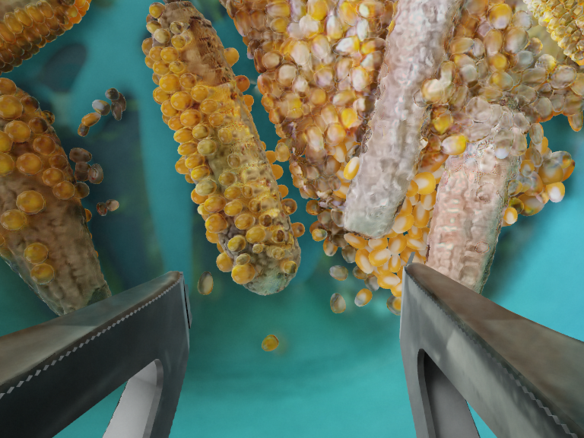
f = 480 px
Q1. How far away from the viewer does the long pale bare cob @ [410, 54] sit? Say it as you would aloud.
A1. twenty centimetres

Q2. Between the point at [370, 306] and the point at [211, 287], what's the distance? Say it as you would aloud.
A2. eight centimetres

Q3. Of the point at [284, 397] and the point at [509, 11], which sits deeper in the scene?
A3. the point at [284, 397]

